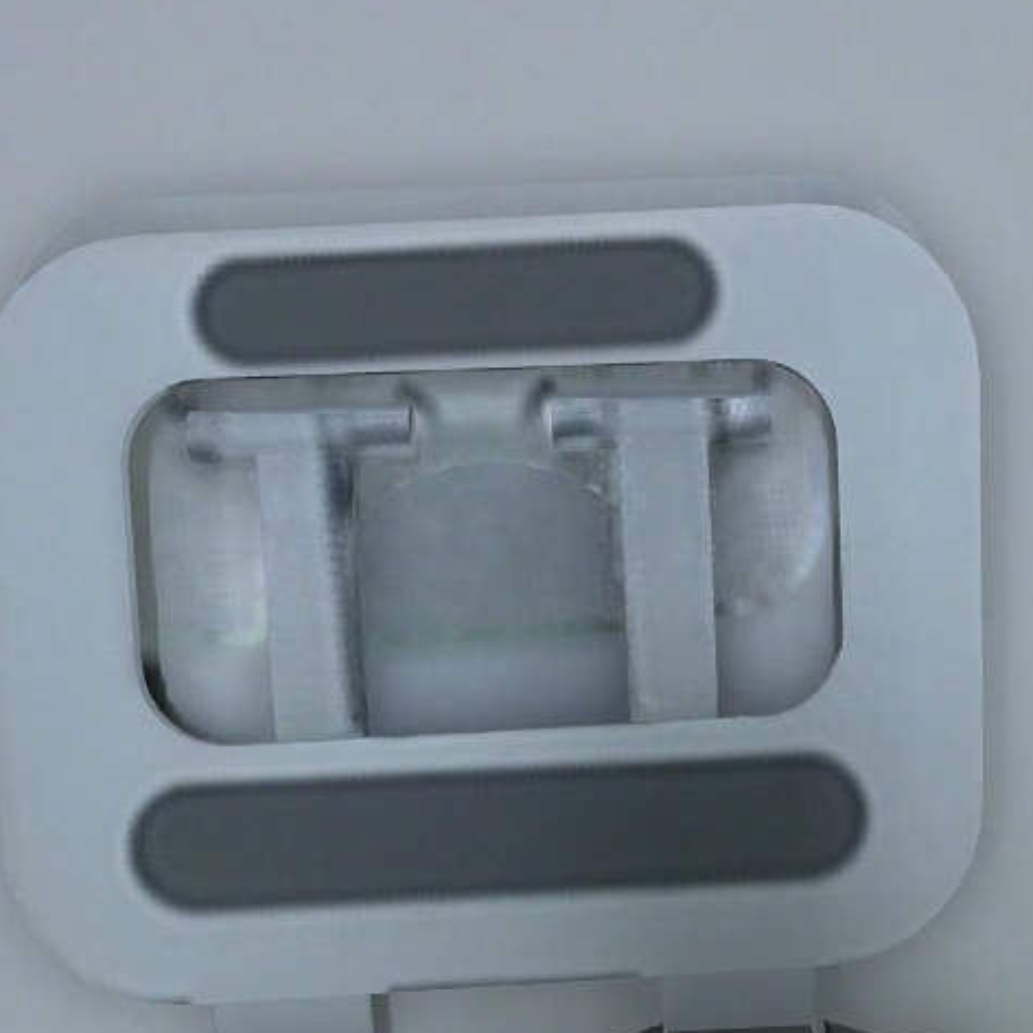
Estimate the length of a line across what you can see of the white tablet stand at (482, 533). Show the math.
Actual size ≈ 12.6 cm
Endpoints: (470, 186), (498, 984)
Apparent size = √((498 - 470)² + (984 - 186)²) = 798 px
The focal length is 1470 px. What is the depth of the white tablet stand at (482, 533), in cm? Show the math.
Depth = focal length · actual size / apparent size = 1470 · 12.6 / 798 = 23.2 cm
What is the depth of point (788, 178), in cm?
23.3
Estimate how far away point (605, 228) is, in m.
0.221
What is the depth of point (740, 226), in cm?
22.2
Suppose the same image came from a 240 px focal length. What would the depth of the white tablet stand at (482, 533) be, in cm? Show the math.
Depth = focal length · actual size / apparent size = 240 · 12.6 / 798 = 3.8 cm
